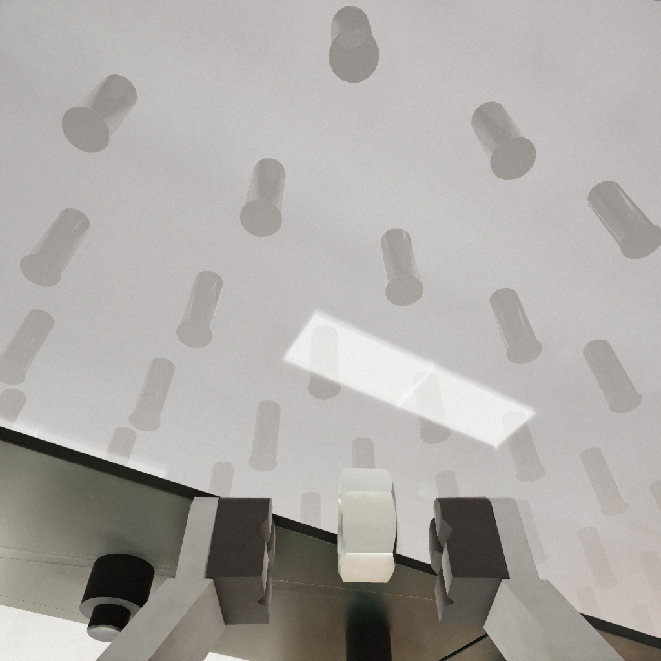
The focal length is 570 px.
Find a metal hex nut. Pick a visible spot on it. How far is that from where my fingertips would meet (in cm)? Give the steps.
Where the fingertips would meet: at (352, 508), depth ~ 11.5 cm
Metal hex nut: at (365, 497), depth ~ 10.7 cm
Ahead = object depth - fingertip depth = 10.7 - 11.5 = -0.8 cm
Right of the fingertips ~ 0.2 cm
Down from the fingertips ~ -0.5 cm
Distance = sqrt(ahead**2 + right**2 + down**2) = sqrt((-0.8)**2 + 0.2**2 + (-0.5)**2) = 1.0 cm
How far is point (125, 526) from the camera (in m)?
0.127
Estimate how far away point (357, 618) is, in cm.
15.6
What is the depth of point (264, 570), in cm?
9.9
